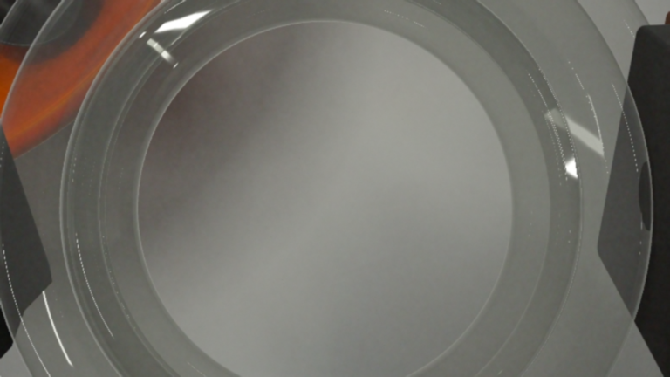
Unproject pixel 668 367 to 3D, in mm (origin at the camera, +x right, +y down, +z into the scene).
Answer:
(28, 15, 59)

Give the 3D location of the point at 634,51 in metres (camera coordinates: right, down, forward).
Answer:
(0.027, -0.013, 0.064)

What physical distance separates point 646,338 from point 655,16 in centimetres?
19.7

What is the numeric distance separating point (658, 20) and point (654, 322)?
7.80 inches

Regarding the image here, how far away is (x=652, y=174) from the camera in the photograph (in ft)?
0.199

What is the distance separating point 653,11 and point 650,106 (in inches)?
7.62

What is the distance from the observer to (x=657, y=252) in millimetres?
60

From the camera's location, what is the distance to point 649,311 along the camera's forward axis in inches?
2.45

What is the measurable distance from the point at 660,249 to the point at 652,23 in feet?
0.645

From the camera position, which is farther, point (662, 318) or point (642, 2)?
point (642, 2)

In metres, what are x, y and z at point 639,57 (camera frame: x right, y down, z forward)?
(0.027, -0.012, 0.063)

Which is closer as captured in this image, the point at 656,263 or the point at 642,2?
the point at 656,263

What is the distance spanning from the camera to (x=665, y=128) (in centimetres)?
5.8

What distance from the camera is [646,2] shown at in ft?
0.757

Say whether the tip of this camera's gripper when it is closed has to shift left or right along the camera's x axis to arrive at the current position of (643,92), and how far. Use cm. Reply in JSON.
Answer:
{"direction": "right", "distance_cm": 2.9}

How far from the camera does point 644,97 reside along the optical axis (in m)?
0.062

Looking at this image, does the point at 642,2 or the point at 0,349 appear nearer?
the point at 0,349

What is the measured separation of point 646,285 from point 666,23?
24mm

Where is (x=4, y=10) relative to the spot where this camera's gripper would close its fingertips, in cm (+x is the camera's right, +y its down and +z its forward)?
(-9.9, -5.1, 14.4)

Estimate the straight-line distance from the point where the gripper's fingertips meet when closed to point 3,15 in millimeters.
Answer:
181

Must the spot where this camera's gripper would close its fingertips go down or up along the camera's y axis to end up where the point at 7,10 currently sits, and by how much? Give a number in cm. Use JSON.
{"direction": "up", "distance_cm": 5.2}

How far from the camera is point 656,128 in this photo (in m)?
0.060

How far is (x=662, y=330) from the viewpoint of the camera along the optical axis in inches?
2.35

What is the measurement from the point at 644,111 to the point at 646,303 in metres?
0.017

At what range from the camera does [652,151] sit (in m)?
0.061
